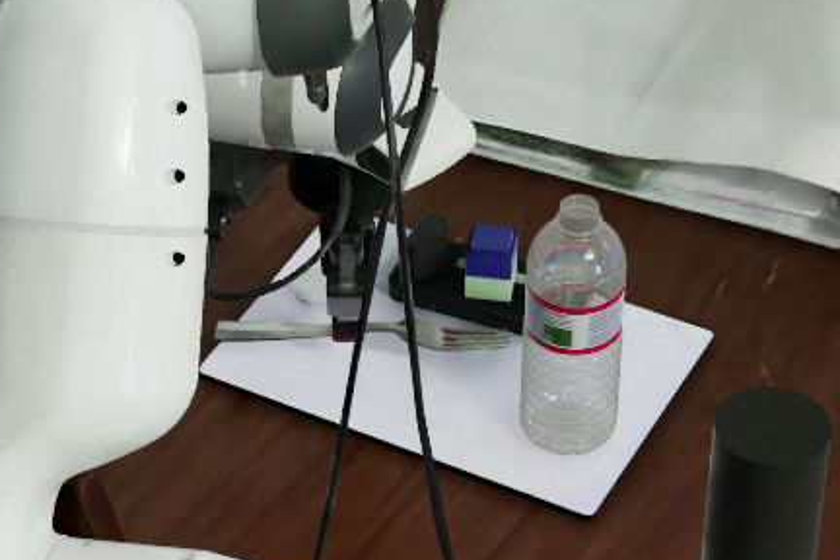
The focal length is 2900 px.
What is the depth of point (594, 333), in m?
1.843
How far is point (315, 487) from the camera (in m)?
1.926
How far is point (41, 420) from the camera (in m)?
1.220
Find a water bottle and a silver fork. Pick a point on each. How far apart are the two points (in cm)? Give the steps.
Water bottle: at (564, 364), depth: about 186.0 cm
Silver fork: at (253, 333), depth: about 197.4 cm
Gap across the image: about 19.9 cm
Depth gap = 197.4 - 186.0 = 11.4 cm
Straight-line distance = sqrt(gap across the image^2 + depth gap^2) = sqrt(19.9^2 + 11.4^2) = 22.9 cm
